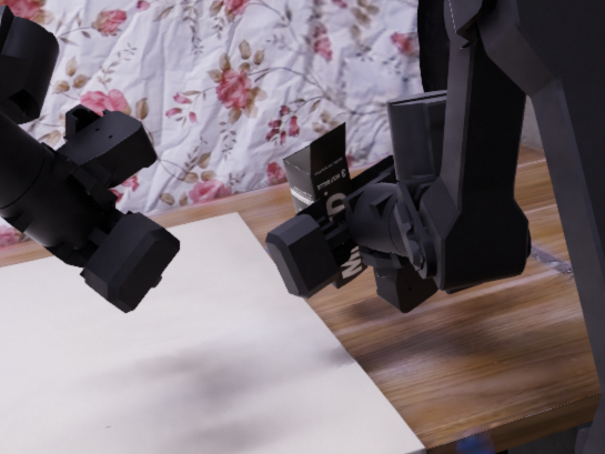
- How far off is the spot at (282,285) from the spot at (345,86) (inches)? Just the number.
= 20.5
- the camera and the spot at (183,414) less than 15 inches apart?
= Nope
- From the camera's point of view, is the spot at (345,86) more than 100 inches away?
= Nope
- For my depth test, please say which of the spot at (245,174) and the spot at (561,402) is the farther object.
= spot at (245,174)
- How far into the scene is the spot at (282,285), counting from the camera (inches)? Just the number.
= 39.9
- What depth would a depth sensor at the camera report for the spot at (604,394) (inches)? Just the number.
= 17.6
